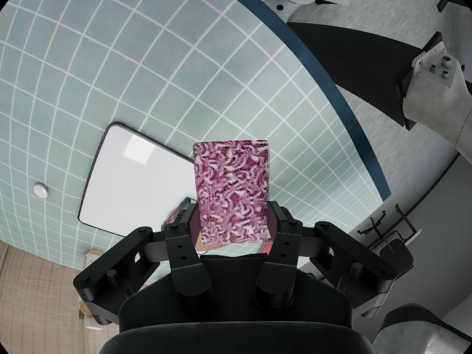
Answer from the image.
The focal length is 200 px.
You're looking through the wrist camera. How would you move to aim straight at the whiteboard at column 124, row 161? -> left by 14.4 centimetres; up by 3.0 centimetres
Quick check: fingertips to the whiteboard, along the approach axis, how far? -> about 9.4 centimetres
